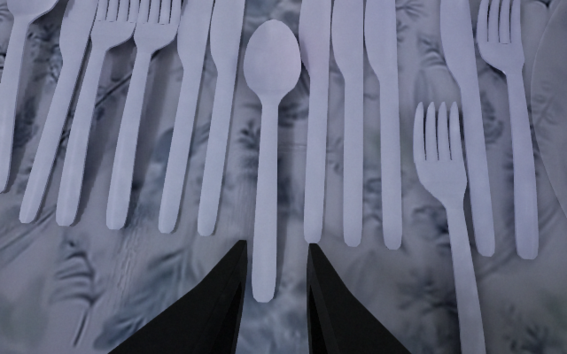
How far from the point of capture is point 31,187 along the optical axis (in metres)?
0.154

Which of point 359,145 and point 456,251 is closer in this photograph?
point 456,251

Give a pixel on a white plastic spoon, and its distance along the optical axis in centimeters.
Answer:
(279,49), 17.2 centimeters

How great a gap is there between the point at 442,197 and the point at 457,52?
91mm

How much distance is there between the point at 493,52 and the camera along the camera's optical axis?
173 millimetres

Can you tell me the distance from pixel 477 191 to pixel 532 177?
0.027 meters

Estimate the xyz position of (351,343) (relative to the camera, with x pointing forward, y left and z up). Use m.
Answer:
(0.057, -0.013, -0.033)

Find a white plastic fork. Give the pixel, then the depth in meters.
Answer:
(452,174), 0.154 meters

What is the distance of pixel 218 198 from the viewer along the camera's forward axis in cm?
15.2

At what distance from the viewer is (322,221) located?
0.149m

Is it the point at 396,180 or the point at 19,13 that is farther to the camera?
the point at 19,13

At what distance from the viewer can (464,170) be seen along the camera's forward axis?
15.5cm

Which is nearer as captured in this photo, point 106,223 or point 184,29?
point 106,223

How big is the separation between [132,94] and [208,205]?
2.92 inches

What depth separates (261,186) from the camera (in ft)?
0.482

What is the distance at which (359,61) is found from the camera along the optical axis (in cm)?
17.3

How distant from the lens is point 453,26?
7.04 inches

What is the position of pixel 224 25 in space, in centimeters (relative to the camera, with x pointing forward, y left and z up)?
(17.9, 3.6, 9.3)

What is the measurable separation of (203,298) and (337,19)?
175 mm

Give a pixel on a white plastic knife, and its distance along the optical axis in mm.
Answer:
(353, 169), 156 mm
